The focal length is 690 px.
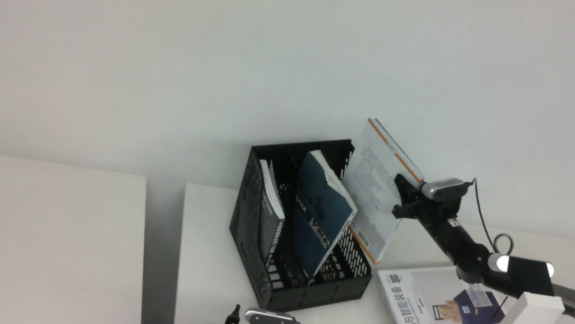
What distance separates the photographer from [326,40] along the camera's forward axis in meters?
1.451

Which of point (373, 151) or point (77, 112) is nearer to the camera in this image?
point (373, 151)

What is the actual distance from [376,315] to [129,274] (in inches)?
22.14

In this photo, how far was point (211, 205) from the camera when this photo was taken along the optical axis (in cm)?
169.1

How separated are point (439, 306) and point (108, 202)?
804 mm

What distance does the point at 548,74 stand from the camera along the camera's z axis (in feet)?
5.007

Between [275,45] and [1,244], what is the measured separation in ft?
2.370

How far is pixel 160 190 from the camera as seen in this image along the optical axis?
68.72 inches

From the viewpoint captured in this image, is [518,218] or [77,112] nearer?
[77,112]

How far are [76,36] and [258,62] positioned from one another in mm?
383

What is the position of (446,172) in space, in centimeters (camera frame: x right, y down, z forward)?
(40.0, 2.8, 172.9)

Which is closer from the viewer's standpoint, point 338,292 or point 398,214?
point 398,214

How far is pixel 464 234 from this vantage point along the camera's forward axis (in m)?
1.236

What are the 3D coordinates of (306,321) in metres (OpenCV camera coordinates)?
(0.043, 0.350, 1.510)

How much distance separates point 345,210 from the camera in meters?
1.432

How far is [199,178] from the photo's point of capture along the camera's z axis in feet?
5.644

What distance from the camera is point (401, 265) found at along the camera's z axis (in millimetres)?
1695
